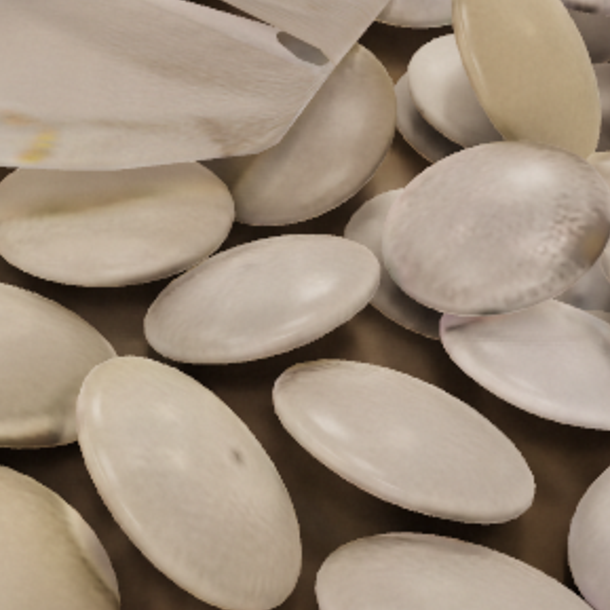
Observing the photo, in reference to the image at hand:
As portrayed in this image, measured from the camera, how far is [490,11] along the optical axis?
9.70 inches

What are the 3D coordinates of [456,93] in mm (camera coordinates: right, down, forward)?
(28, -38, 264)

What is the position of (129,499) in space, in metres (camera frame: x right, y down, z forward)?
(-0.022, 0.025, 0.180)

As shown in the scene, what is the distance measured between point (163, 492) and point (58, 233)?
6.2cm

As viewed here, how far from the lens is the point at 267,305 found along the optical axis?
0.21 metres

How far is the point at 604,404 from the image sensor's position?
0.719ft

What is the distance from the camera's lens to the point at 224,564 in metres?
0.18

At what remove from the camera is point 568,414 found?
0.22m

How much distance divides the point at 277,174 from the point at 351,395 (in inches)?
2.09

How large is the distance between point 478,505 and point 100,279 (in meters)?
0.07

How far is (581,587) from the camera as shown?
0.21 m

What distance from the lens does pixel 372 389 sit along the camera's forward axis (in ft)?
0.69

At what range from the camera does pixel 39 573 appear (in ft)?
0.61

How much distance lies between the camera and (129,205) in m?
0.23

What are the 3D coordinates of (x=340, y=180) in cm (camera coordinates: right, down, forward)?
(0.6, -2.1, 24.4)
